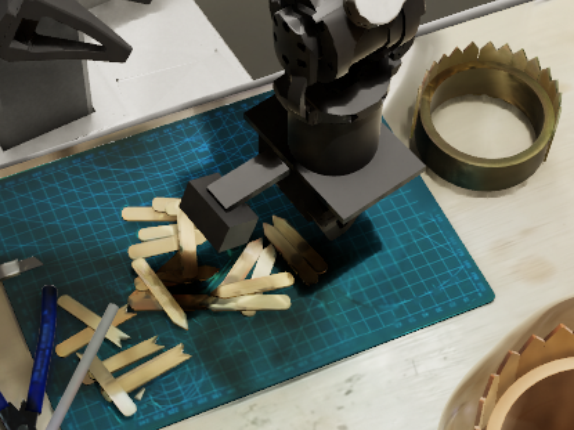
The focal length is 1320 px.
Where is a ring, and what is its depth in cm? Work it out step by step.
Pixel: (455, 79)
Endpoints: (475, 190), (500, 47)
Apparent size = sqrt((500 - 475)^2 + (190 - 47)^2) = 145 px
Real size ≈ 10.7 cm
Distance from the camera = focal length * real size / apparent size = 1320 * 10.7 / 145 = 97.4 cm
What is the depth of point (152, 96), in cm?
159.2
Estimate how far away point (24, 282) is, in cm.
90.5
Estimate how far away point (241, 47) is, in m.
1.96
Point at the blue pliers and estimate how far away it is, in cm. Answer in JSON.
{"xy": [29, 408], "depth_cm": 84.2}
